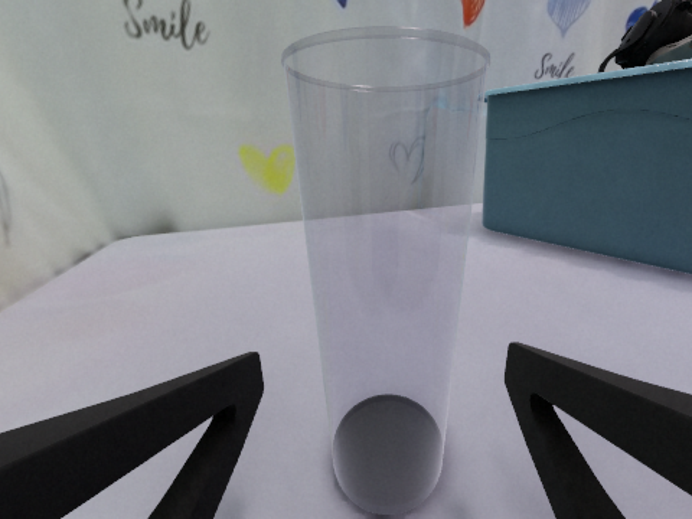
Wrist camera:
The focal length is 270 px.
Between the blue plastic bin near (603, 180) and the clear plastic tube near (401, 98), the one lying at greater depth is the blue plastic bin.
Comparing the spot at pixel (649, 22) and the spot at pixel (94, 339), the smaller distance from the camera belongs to the spot at pixel (94, 339).
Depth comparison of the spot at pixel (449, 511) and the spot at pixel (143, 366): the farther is the spot at pixel (143, 366).
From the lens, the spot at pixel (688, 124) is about 18.7 cm away.
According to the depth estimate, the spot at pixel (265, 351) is 18.1 cm from the camera.
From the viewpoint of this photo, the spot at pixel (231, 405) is 7.4 cm away.
